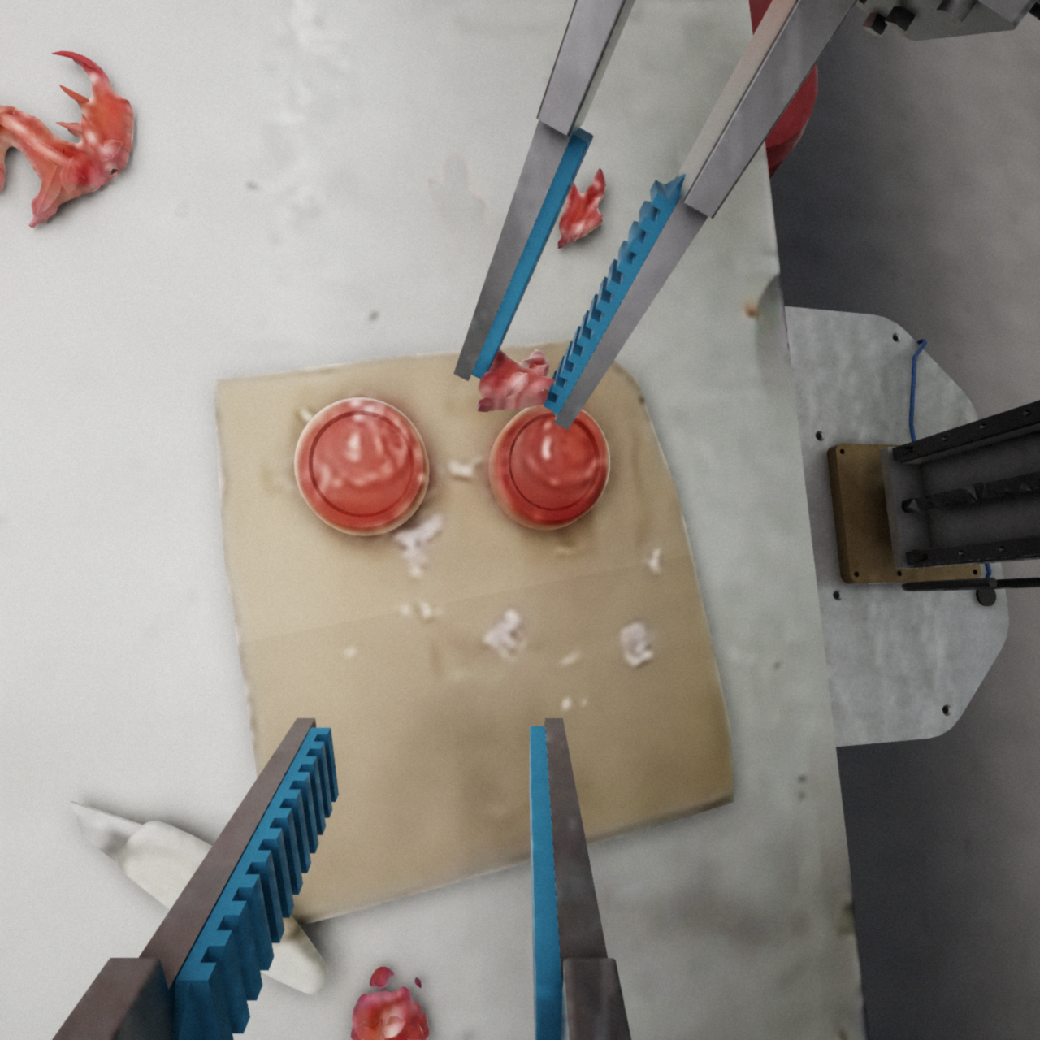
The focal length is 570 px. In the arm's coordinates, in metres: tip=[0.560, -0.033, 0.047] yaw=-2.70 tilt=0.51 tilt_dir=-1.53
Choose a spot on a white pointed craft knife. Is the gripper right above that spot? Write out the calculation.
White pointed craft knife: pixel (174, 865)
Spot straight below the gripper: (418, 705)
Offset right in the image ≈ -0.064 m
Offset up in the image ≈ -0.039 m
Image right, in the arm's axes = (cos(yaw), sin(yaw)) = (cos(-2.70), sin(-2.70)) = (-0.904, -0.427)
Image up, in the arm's axes = (-sin(yaw), cos(yaw)) = (0.427, -0.904)
Move = offset right * image right + offset up * image up = -0.064 * (-0.904, -0.427) + (-0.039) * (0.427, -0.904) = (0.041, 0.063) m
Goal = tip + move = (0.560, -0.033) + (0.041, 0.063) = (0.601, 0.030) m
Length of the move = sqrt(0.041^2 + 0.063^2) = 0.075 m
Lined up (within 0.02 m)? 0.075 >= 0.02, so no
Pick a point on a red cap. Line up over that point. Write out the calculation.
Red cap: pixel (342, 461)
Spot straight below the gripper: (418, 705)
Offset right in the image ≈ -0.025 m
Offset up in the image ≈ 0.073 m
Image right, in the arm's axes = (cos(yaw), sin(yaw)) = (cos(-2.70), sin(-2.70)) = (-0.904, -0.427)
Image up, in the arm's axes = (-sin(yaw), cos(yaw)) = (0.427, -0.904)
Move = offset right * image right + offset up * image up = -0.025 * (-0.904, -0.427) + 0.073 * (0.427, -0.904) = (0.054, -0.055) m
Goal = tip + move = (0.560, -0.033) + (0.054, -0.055) = (0.614, -0.088) m
Length of the move = sqrt(0.054^2 + (-0.055)^2) = 0.077 m
Lined up before the move (within 0.02 m)? 0.077 >= 0.02, so no
